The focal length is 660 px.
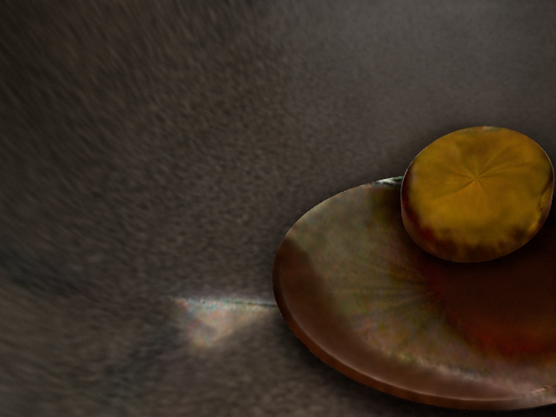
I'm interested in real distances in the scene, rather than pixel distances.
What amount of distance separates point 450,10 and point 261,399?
0.252m

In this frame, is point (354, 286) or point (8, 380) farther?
point (354, 286)

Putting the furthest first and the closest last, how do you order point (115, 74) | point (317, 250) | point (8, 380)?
point (115, 74) → point (317, 250) → point (8, 380)

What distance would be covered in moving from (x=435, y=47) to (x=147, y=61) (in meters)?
0.160

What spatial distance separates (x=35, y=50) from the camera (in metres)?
0.270

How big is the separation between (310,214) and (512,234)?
8.5cm

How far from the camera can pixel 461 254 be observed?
0.268m

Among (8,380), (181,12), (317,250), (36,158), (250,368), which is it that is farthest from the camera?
(181,12)

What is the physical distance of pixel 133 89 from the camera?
12.25 inches

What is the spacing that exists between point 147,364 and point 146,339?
0.014 metres

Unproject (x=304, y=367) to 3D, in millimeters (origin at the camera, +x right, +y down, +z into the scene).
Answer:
(10, 57, 236)

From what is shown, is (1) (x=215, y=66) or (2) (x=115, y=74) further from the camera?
(1) (x=215, y=66)

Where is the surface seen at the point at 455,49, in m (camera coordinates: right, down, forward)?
(0.098, -0.088, 0.364)

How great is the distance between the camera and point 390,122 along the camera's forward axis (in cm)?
34.7

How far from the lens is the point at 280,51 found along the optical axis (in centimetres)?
35.8

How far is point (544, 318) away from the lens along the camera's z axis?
9.54 inches

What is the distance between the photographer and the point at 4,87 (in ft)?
0.830

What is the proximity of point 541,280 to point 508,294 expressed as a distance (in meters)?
0.017

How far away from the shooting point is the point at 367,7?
0.371 metres

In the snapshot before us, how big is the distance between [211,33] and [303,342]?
18.5 centimetres

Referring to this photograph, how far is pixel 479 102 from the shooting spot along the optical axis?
13.69 inches

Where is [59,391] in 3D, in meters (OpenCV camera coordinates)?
(-0.064, 0.054, 0.194)

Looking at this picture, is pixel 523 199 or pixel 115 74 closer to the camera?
pixel 523 199
